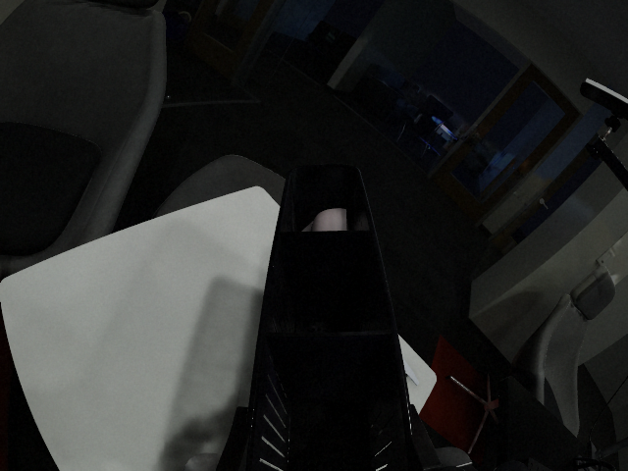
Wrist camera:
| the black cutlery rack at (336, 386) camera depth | 159 mm |
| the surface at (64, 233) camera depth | 440 mm |
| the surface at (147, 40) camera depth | 582 mm |
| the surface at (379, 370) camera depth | 142 mm |
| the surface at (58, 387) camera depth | 155 mm |
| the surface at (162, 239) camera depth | 313 mm |
